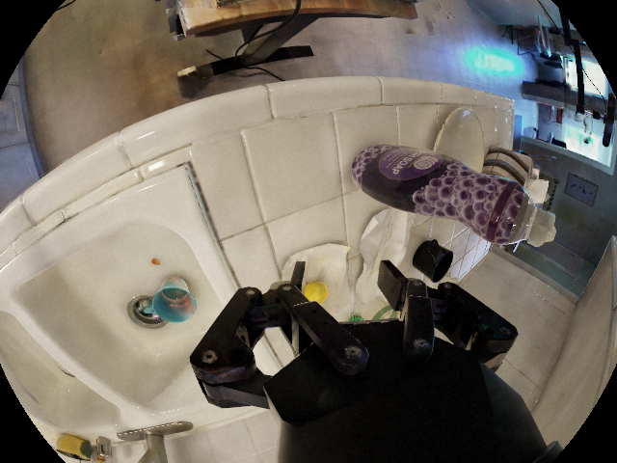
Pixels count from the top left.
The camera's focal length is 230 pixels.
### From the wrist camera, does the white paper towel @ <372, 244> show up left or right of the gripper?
Right, judging by the image.

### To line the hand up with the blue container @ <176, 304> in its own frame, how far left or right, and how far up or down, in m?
It's 0.31 m to the left and 0.21 m down.

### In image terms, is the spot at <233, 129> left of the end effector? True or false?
true

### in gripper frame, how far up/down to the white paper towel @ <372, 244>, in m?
Go 0.05 m down.

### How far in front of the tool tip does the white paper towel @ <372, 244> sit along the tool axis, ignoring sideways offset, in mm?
186 mm from the fingertips.

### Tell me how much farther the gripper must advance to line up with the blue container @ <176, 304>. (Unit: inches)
Roughly 9 in ahead of the tips.

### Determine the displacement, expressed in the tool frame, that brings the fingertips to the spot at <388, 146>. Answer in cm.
The fingertips will meet the spot at <388, 146> after a gripper-frame move of 8 cm to the right, 11 cm up and 13 cm forward.

